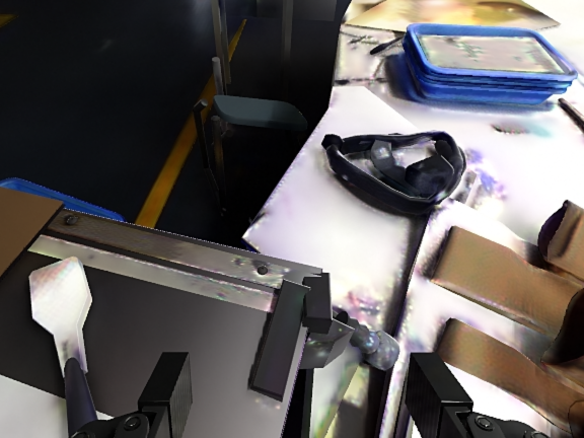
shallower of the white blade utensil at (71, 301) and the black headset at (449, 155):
white blade utensil
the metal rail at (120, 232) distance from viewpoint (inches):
11.6
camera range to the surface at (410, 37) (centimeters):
71.5
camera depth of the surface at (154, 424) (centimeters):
7.6
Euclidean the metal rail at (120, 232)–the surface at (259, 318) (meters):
0.148
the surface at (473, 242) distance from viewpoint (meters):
0.395
